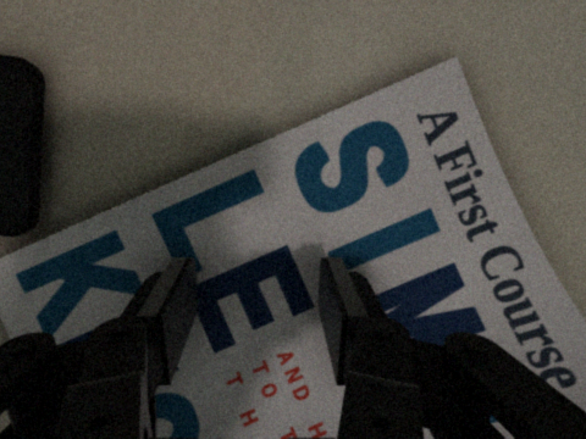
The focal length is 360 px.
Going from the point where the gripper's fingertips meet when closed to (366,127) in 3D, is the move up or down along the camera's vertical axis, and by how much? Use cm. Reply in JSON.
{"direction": "up", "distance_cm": 5.9}

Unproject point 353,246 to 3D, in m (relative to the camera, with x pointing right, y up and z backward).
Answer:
(0.023, -0.011, -0.143)

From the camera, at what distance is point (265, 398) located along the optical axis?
0.141 meters

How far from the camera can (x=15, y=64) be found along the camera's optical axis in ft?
0.440

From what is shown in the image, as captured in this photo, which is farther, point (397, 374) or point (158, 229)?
point (158, 229)

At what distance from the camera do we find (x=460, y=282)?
0.474 feet

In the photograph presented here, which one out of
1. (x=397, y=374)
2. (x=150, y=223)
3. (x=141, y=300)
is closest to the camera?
(x=397, y=374)

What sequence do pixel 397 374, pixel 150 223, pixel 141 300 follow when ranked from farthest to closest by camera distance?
1. pixel 150 223
2. pixel 141 300
3. pixel 397 374

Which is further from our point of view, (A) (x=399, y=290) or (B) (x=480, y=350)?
(A) (x=399, y=290)

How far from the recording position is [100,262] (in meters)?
0.137

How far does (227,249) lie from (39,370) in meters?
0.076

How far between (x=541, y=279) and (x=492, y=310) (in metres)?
0.021

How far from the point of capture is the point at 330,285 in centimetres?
10.8

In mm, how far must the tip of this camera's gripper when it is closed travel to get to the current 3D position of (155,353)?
43

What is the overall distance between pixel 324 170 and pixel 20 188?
0.397 feet

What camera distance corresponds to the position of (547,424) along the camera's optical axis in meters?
0.063

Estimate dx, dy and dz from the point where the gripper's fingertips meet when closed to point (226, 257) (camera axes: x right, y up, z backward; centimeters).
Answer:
(-1.4, 0.9, -1.6)

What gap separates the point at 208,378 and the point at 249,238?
0.057m

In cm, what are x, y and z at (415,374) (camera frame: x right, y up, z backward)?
(2.6, -3.3, -8.0)

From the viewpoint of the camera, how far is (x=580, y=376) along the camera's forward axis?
0.135m

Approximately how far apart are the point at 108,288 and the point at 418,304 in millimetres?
122

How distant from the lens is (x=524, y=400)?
2.66 inches

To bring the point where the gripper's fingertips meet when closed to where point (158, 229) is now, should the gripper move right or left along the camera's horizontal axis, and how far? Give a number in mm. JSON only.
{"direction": "left", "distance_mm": 40}

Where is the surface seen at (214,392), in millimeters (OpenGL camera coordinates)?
(-31, -67, -140)

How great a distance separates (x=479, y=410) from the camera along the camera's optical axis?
0.078 metres

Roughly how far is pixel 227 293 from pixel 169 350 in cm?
4.7
